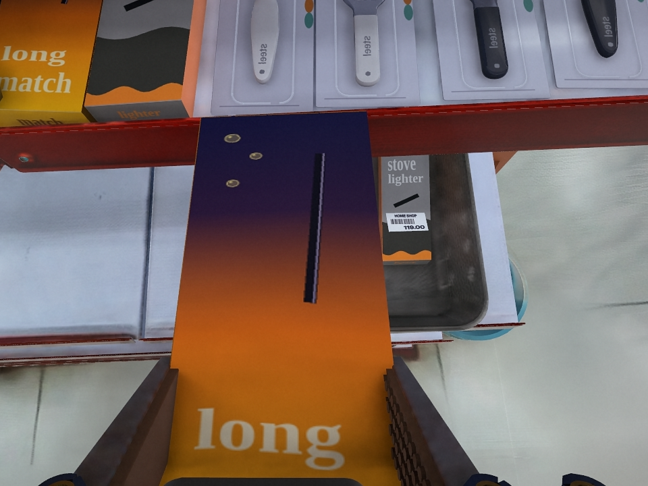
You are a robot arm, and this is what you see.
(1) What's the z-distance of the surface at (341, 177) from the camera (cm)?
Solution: 17.4 centimetres
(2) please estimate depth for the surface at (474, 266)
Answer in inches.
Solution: 20.9 inches
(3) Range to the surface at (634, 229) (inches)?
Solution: 50.7 inches
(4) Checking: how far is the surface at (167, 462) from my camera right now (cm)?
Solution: 12.1 centimetres
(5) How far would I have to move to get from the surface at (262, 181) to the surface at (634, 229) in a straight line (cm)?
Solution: 143.1 centimetres
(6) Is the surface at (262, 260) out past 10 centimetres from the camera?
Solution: yes
